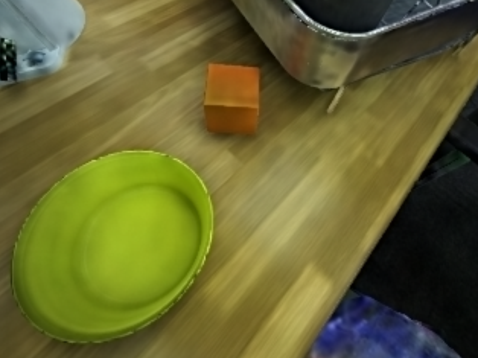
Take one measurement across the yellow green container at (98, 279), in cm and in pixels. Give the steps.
Real span ≈ 12.2 cm
Opposite edges: (51, 187), (171, 307)
Apparent span = √((171 − 51)² + (307 − 187)²) = 170 px
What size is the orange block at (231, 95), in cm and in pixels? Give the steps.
Real span ≈ 6.8 cm
Opposite edges: (231, 65), (231, 132)
Apparent span = 132 − 65 = 67 px
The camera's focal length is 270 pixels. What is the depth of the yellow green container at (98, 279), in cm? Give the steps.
Depth = focal length × real span / apparent span = 270 × 12.2 / 170 = 19.4 cm
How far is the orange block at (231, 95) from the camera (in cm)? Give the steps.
Depth = focal length × real span / apparent span = 270 × 6.8 / 67 = 27.4 cm
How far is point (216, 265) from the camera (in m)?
0.23
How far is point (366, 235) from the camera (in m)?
0.26
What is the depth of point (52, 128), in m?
0.27
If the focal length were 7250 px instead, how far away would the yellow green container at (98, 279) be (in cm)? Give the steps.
Depth = focal length × real span / apparent span = 7250 × 12.2 / 170 = 520.3 cm
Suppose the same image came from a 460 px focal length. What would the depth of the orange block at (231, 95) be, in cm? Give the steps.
Depth = focal length × real span / apparent span = 460 × 6.8 / 67 = 46.7 cm
